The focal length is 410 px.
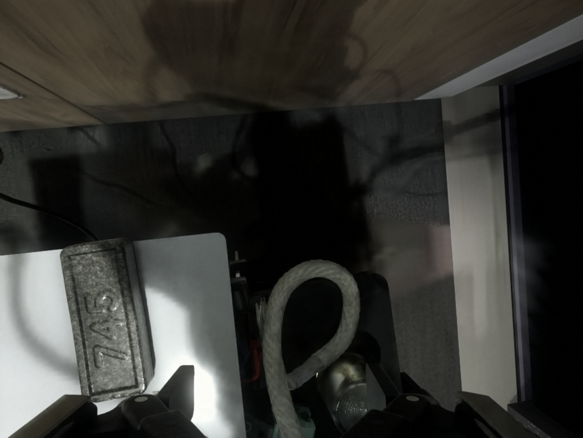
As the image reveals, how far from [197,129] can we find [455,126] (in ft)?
2.70

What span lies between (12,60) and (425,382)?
4.616ft

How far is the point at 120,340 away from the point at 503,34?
0.79m

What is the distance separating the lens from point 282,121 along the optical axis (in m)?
1.26

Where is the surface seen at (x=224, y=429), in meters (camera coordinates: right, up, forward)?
(-0.060, -0.187, 0.365)

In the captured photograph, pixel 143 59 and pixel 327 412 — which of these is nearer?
pixel 327 412

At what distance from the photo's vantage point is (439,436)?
0.417 ft

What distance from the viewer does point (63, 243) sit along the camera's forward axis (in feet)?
3.89

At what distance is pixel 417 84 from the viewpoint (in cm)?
108.7

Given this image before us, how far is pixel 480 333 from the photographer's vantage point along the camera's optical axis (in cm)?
140.6

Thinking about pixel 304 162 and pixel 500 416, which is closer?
pixel 500 416

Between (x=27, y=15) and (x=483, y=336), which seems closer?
(x=27, y=15)

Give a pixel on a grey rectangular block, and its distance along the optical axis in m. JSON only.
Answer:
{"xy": [105, 364], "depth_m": 0.327}

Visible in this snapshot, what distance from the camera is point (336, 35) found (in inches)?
25.92

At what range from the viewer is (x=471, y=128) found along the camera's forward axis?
135.4 centimetres

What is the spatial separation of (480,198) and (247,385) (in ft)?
3.97

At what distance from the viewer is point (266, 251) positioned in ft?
4.19

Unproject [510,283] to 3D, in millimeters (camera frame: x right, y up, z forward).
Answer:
(752, -222, 1409)
